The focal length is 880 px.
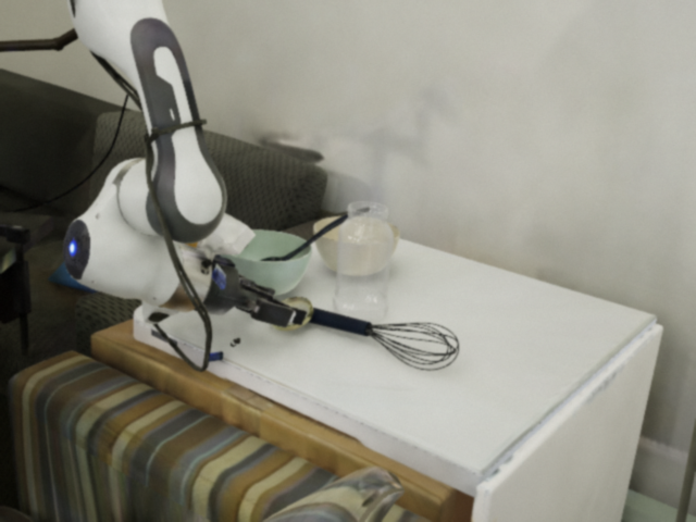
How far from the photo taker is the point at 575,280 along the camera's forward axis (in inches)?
68.56

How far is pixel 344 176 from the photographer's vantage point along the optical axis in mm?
2028

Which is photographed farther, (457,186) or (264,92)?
(264,92)

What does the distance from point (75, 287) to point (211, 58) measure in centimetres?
67.2

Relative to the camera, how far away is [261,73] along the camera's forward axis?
2.10 meters

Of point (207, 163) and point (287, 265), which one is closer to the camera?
point (207, 163)

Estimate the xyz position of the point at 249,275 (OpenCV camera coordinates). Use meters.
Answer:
(-0.150, 0.022, 1.346)

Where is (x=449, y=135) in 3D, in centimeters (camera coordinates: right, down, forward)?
(21.2, -26.1, 183.3)

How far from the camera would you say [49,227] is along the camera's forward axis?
1.49 m

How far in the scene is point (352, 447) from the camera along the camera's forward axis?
1072mm

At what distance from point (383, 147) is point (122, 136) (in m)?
0.67

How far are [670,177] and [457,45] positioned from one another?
0.50 m

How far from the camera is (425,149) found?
1877 mm

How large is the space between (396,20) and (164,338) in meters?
0.95

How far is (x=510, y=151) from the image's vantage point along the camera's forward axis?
1759mm

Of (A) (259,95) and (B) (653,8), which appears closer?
(B) (653,8)

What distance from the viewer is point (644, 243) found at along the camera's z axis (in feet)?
5.38
